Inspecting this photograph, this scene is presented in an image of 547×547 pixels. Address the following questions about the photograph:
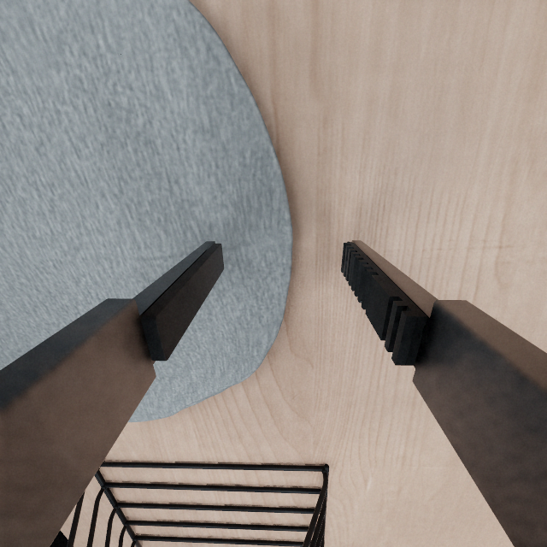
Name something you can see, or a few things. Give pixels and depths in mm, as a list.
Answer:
- black wire rack [320, 502]: 162 mm

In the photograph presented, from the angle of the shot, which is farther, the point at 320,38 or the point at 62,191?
the point at 62,191

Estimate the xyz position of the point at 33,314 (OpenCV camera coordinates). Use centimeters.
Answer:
(-13.4, 2.3, 13.3)

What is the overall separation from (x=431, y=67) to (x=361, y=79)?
0.081ft

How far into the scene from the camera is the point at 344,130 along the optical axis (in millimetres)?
96

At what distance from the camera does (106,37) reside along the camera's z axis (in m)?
0.084

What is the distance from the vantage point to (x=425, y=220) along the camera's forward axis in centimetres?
10.8

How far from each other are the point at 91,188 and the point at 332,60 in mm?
111

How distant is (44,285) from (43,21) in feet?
0.361

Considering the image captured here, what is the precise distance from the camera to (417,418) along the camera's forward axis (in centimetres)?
15.9

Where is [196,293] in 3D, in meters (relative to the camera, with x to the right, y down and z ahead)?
(-0.022, 0.006, 0.068)

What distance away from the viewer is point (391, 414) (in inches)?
6.22

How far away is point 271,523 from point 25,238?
29.6 cm

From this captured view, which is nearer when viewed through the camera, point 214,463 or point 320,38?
point 320,38

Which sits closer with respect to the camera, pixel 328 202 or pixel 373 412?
pixel 328 202

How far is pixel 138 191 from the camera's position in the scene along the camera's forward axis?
104mm

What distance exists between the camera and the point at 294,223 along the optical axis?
0.111 metres

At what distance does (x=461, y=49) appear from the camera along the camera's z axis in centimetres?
8.4
